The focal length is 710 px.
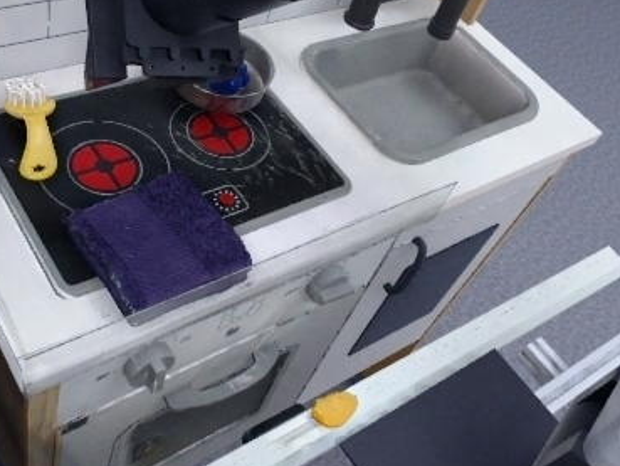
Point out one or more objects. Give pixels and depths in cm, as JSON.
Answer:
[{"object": "yellow brush", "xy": [34, 110], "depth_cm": 56.4}, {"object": "toy oven door", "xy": [231, 406], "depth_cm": 79.3}, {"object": "oven knob", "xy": [143, 369], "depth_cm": 53.1}]

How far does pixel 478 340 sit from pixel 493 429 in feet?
0.252

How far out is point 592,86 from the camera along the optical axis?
2138 millimetres

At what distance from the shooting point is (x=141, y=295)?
1.631ft

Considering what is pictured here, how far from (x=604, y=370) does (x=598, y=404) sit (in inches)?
9.10

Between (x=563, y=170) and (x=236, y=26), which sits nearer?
(x=236, y=26)

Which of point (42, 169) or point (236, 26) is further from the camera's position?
point (42, 169)

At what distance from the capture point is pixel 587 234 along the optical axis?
5.631 ft

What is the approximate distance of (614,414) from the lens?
0.335 metres

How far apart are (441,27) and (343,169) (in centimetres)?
17.1

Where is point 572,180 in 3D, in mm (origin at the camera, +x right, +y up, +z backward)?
(642, 129, -1830)

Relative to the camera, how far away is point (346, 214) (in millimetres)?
626

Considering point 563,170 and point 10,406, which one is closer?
point 10,406

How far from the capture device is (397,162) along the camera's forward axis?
27.06 inches

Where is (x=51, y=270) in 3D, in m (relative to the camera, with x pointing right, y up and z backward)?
(-0.186, -0.027, -0.500)

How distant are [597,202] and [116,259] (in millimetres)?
1545

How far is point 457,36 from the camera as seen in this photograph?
862 mm

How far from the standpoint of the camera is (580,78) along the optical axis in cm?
215.0
